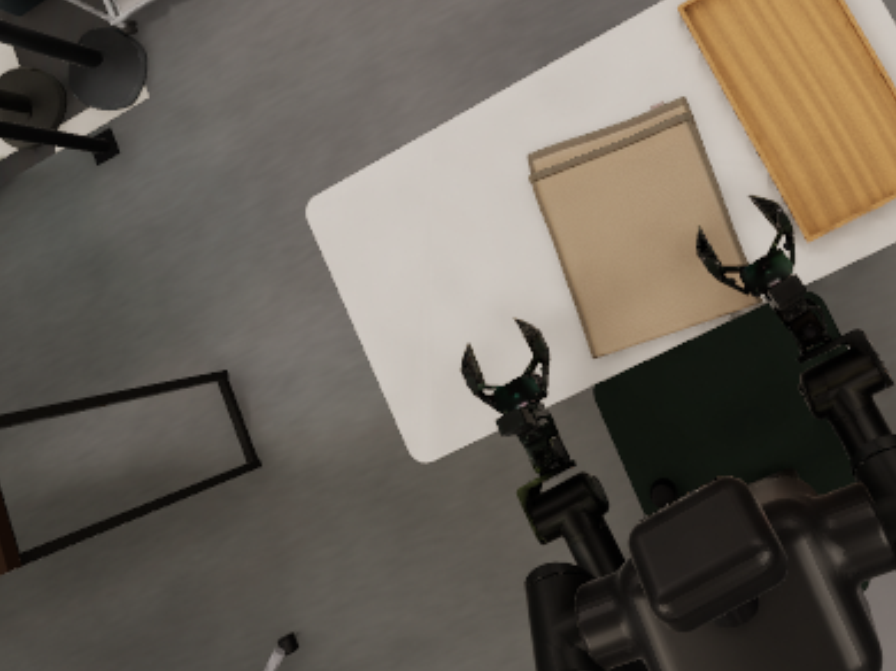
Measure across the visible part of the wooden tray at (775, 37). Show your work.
Real size ≈ 23.9 cm
Edges: (749, 125), (868, 57)
Size in pixels = √((868 − 749)² + (125 − 57)²) = 137 px
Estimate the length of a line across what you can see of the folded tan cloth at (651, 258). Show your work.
Real size ≈ 40.8 cm
Edges: (604, 128), (677, 330)
Size in pixels = √((677 − 604)² + (330 − 128)²) = 215 px
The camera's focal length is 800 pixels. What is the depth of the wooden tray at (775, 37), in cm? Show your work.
Depth = focal length × real size / size in pixels = 800 × 23.9 / 137 = 139.6 cm
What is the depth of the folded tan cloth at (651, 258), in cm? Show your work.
Depth = focal length × real size / size in pixels = 800 × 40.8 / 215 = 151.8 cm
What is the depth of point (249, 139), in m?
2.635
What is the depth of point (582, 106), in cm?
155.8
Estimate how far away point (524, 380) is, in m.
1.368
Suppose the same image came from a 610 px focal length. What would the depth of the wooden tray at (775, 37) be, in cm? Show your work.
Depth = focal length × real size / size in pixels = 610 × 23.9 / 137 = 106.4 cm
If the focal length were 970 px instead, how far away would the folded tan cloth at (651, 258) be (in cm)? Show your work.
Depth = focal length × real size / size in pixels = 970 × 40.8 / 215 = 184.1 cm
